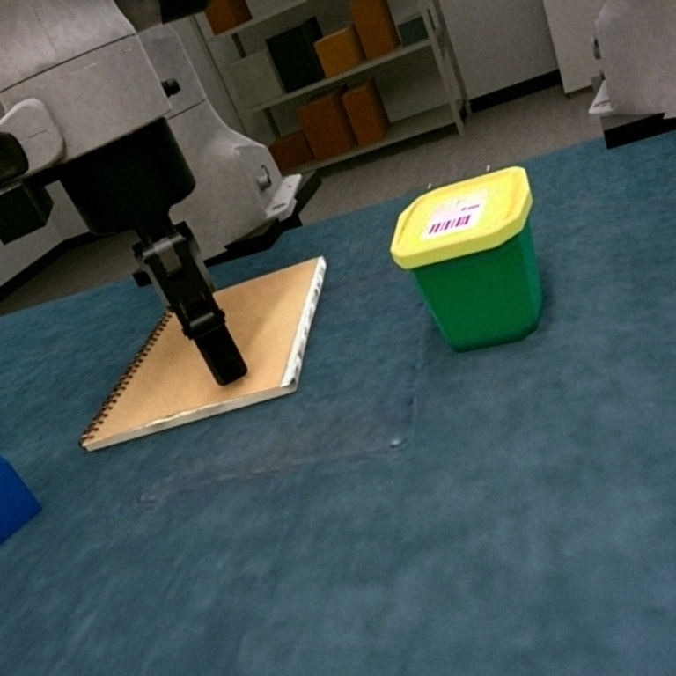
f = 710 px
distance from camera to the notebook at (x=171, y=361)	537 mm.
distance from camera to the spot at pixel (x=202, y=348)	446 mm.
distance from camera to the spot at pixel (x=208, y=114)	728 mm.
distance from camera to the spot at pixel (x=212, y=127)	731 mm.
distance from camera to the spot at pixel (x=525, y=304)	380 mm.
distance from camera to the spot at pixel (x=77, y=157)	400 mm.
